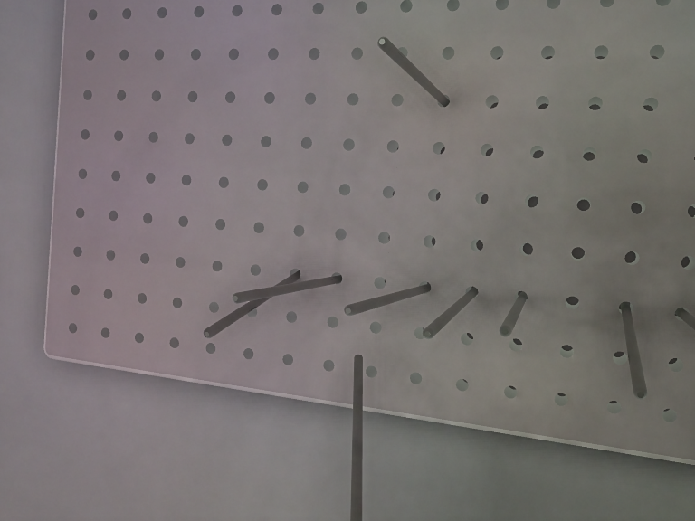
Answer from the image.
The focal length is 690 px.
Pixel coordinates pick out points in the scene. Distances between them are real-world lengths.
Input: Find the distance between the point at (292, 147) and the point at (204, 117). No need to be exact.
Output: Roughly 1 in.
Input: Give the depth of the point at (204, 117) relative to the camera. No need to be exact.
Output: Roughly 6 in.
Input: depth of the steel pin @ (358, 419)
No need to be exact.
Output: Roughly 5 in.
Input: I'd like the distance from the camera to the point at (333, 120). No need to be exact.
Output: Roughly 6 in.
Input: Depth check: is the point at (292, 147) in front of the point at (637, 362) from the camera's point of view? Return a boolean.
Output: False
